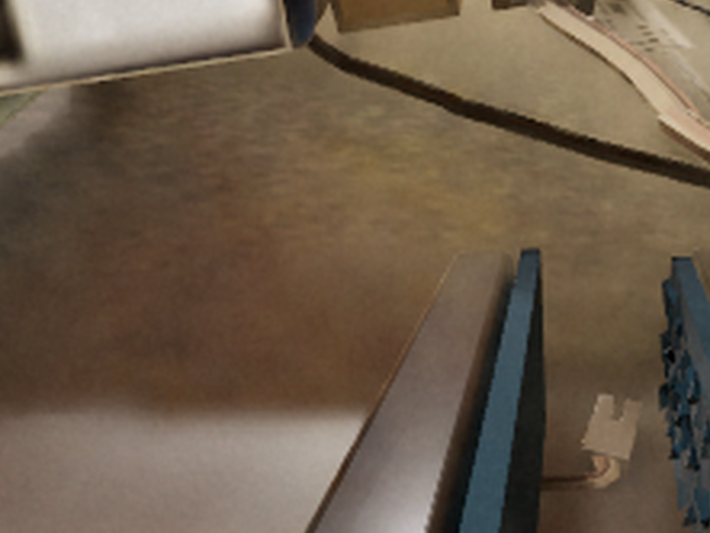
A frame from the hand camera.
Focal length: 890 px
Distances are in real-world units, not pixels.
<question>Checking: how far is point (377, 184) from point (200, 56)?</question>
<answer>roughly 12.3cm</answer>
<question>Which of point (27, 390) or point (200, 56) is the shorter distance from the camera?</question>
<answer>Point (200, 56), it seems.</answer>
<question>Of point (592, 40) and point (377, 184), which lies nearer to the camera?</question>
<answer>That would be point (592, 40).</answer>
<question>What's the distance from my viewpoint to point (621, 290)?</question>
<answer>Maybe 15.2cm.</answer>
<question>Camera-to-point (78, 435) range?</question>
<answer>11.9cm or so.</answer>
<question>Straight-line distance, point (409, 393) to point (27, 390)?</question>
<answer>Roughly 8.1cm in a straight line.</answer>
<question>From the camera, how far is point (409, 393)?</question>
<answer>Roughly 6.1cm from the viewpoint.</answer>
